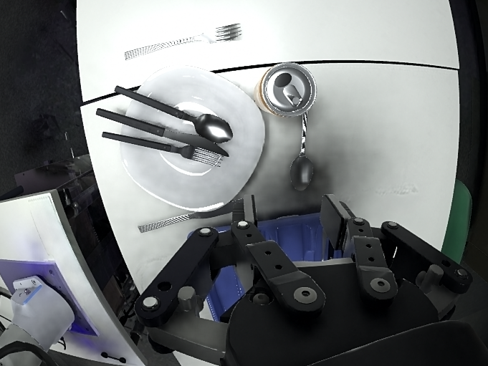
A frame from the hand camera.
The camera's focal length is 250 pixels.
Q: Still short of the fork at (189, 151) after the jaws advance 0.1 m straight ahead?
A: yes
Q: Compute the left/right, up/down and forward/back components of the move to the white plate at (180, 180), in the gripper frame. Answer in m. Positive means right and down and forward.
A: (-0.134, 0.061, 0.222)
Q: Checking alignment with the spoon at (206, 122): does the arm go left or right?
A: left
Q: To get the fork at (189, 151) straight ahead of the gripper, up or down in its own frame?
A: down
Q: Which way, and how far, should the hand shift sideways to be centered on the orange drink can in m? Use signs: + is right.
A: 0.013
